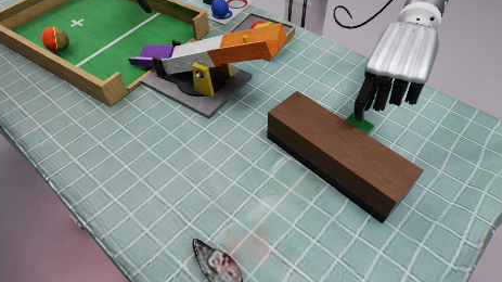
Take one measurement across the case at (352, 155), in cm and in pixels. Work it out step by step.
Physical size ≈ 23.5 cm
Edges: (281, 102), (406, 196)
Size in the image = sqrt((406 - 281)^2 + (196 - 102)^2) = 156 px
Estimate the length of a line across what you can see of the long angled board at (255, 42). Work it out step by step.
Physical size ≈ 12.0 cm
Edges: (213, 51), (286, 36)
Size in the image = sqrt((286 - 213)^2 + (51 - 36)^2) = 75 px
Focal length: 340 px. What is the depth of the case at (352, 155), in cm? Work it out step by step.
Distance from the camera = focal length * physical size / size in the image = 340 * 23.5 / 156 = 51.2 cm
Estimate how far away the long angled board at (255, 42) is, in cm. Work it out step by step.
Distance from the camera = focal length * physical size / size in the image = 340 * 12.0 / 75 = 54.4 cm
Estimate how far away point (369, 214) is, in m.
0.500
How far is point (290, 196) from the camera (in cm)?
52.0
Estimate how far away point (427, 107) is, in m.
0.633
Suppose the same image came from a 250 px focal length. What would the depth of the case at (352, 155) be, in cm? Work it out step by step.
Distance from the camera = focal length * physical size / size in the image = 250 * 23.5 / 156 = 37.7 cm
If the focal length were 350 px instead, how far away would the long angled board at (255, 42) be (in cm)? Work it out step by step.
Distance from the camera = focal length * physical size / size in the image = 350 * 12.0 / 75 = 56.0 cm
